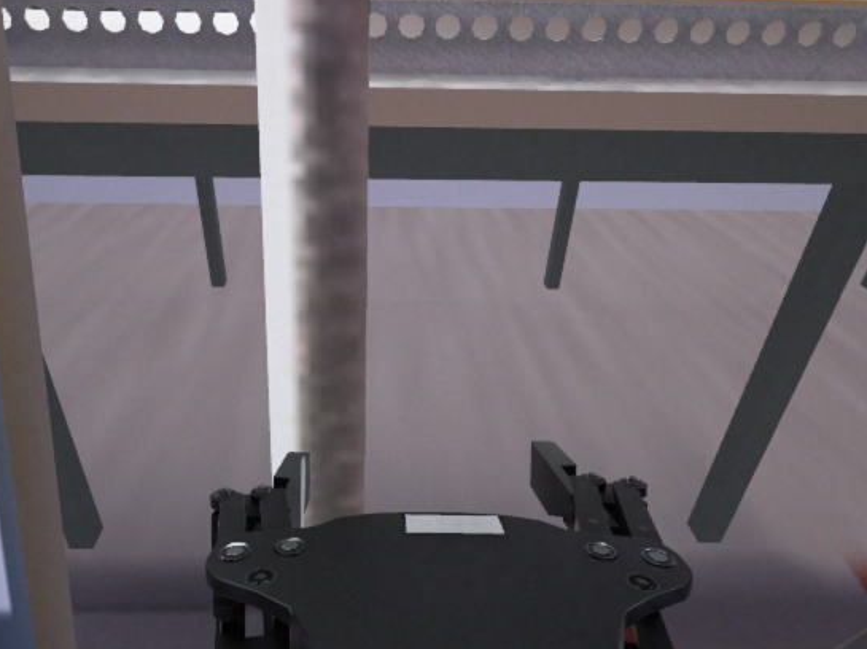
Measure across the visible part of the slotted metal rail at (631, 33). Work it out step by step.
Physical size ≈ 3.6 cm
Edge pixels: (630, 77), (632, 5)
Size in the image = √((632 − 630)² + (77 − 5)²) = 72 px
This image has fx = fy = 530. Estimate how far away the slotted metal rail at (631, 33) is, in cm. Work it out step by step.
Depth = focal length × physical size / size in the image = 530 × 3.6 / 72 = 26.5 cm
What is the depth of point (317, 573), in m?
0.094
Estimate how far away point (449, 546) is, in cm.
10.3
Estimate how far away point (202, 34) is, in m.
0.276
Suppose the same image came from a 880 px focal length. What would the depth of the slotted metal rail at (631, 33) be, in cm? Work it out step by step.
Depth = focal length × physical size / size in the image = 880 × 3.6 / 72 = 44.0 cm
